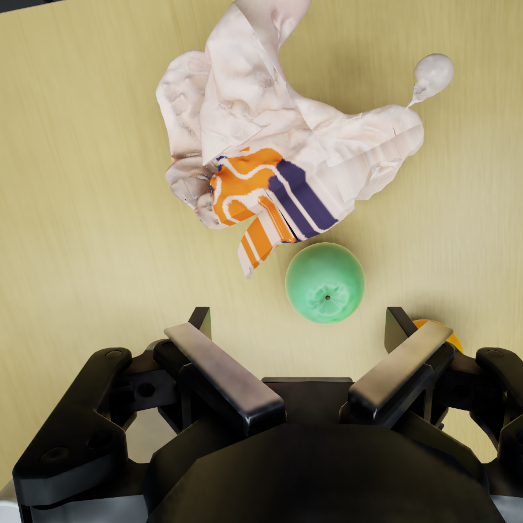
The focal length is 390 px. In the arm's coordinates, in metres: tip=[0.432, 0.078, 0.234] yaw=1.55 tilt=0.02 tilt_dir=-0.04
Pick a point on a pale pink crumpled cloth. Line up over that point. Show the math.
Pale pink crumpled cloth: at (213, 108)
Spot straight below the gripper: (290, 228)
Gap right in the picture ≈ -0.057 m
Gap up in the picture ≈ 0.111 m
Picture right, in the arm's axes = (cos(yaw), sin(yaw)) = (cos(1.55), sin(1.55)) = (0.021, 1.000)
Picture up, in the arm's axes = (-sin(yaw), cos(yaw)) = (-1.000, 0.021)
Move = gap right × picture right + gap up × picture up = -0.057 × (0.021, 1.000) + 0.111 × (-1.000, 0.021) = (-0.112, -0.055) m
Goal = tip + move = (0.432, 0.078) + (-0.112, -0.055) = (0.320, 0.023) m
Distance to move = √((-0.112)² + (-0.055)²) = 0.125 m
Lined up to begin with (within 0.02 m)? 0.125 ≥ 0.02, so no
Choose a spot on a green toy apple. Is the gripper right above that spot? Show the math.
Green toy apple: at (310, 286)
Spot straight below the gripper: (290, 228)
Gap right in the picture ≈ 0.018 m
Gap up in the picture ≈ -0.038 m
Picture right, in the arm's axes = (cos(yaw), sin(yaw)) = (cos(1.55), sin(1.55)) = (0.021, 1.000)
Picture up, in the arm's axes = (-sin(yaw), cos(yaw)) = (-1.000, 0.021)
Move = gap right × picture right + gap up × picture up = 0.018 × (0.021, 1.000) + (-0.038) × (-1.000, 0.021) = (0.038, 0.017) m
Goal = tip + move = (0.432, 0.078) + (0.038, 0.017) = (0.470, 0.095) m
Distance to move = √(0.038² + 0.017²) = 0.042 m
Lined up (within 0.02 m)? 0.042 ≥ 0.02, so no
